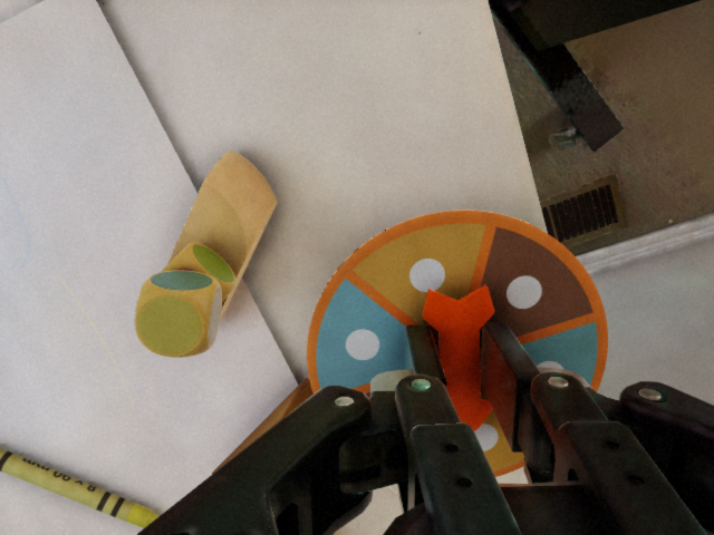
What is the true 3D distance from the point at 552,431 to the point at 227,83? Roughly is fine. Answer: 15 cm.
What is the true 3D distance from the yellow crayon @ 137,518 to the colour die @ 162,311? Roughly is fine. Answer: 14 cm.
What is the true 3D distance from the point at 489,371 to the point at 7,205? Roughly is fine. Answer: 18 cm.
What is the true 3D distance from the point at 105,309 to the point at 277,149? Roughly is fine. Answer: 9 cm.
Tell me the distance from the viewpoint to the yellow crayon @ 137,518. Roughly is fine. Answer: 23 cm.
